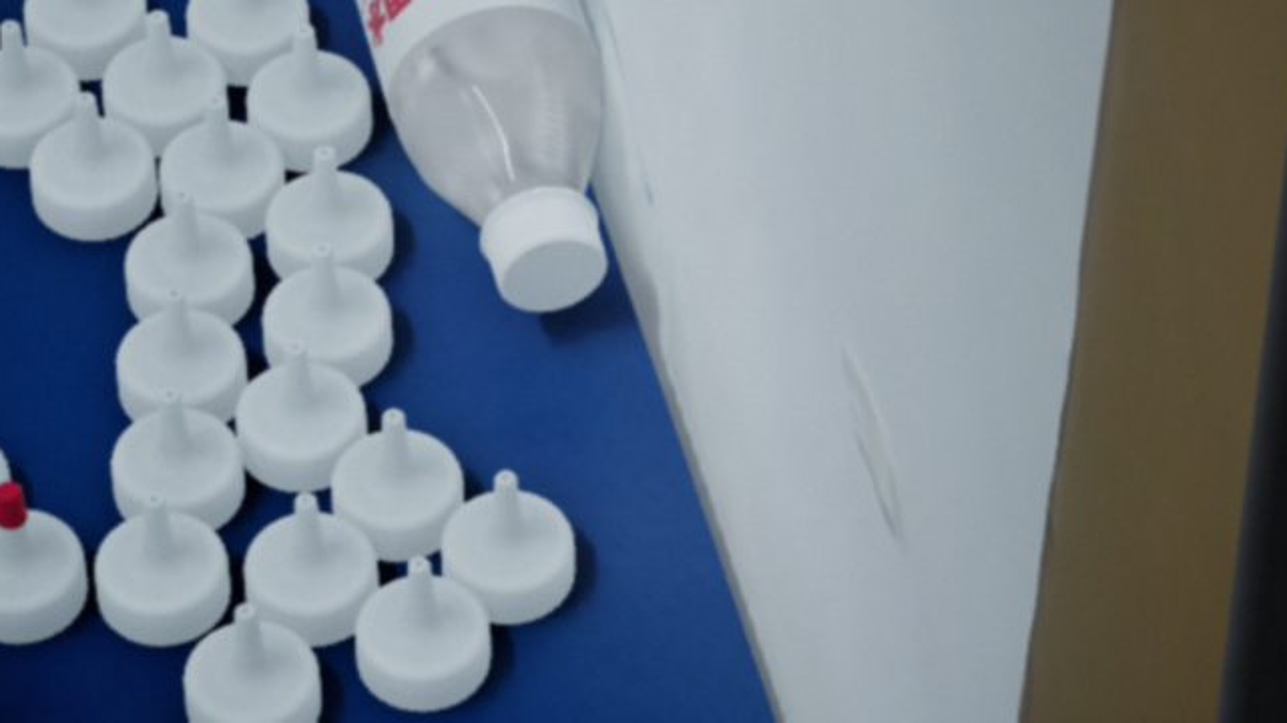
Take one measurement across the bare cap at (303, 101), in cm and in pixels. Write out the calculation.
Physical size ~ 3.4 cm
Endpoints: (264, 66), (359, 151)
Size in the image = sqrt((359 - 264)**2 + (151 - 66)**2) = 127 px
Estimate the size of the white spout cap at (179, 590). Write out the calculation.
Physical size ~ 3.5 cm
Endpoints: (104, 539), (220, 618)
Size in the image = sqrt((220 - 104)**2 + (618 - 539)**2) = 140 px
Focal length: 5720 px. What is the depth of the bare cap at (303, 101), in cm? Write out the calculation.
Distance from the camera = focal length * physical size / size in the image = 5720 * 3.4 / 127 = 153.1 cm
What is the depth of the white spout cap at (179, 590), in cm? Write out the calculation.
Distance from the camera = focal length * physical size / size in the image = 5720 * 3.5 / 140 = 143.0 cm
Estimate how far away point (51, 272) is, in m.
1.49
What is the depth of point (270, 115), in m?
1.51
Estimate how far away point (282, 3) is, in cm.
153.6
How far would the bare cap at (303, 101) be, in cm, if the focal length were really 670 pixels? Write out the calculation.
Distance from the camera = focal length * physical size / size in the image = 670 * 3.4 / 127 = 17.9 cm
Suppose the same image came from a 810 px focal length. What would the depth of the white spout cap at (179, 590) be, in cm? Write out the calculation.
Distance from the camera = focal length * physical size / size in the image = 810 * 3.5 / 140 = 20.2 cm
